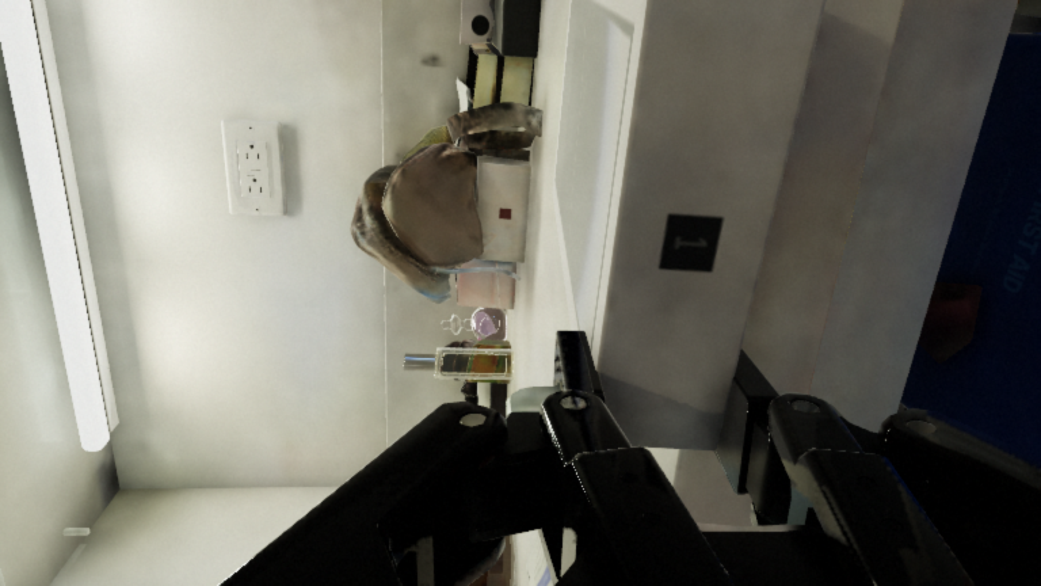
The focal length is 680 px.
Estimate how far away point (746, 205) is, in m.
0.125
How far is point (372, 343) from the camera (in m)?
0.900
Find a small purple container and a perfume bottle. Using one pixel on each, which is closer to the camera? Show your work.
Small purple container: pixel (483, 322), depth ≈ 82.1 cm
Perfume bottle: pixel (445, 360), depth ≈ 72.3 cm
Compare the depths: 72.3 < 82.1
Answer: perfume bottle
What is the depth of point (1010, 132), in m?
0.254
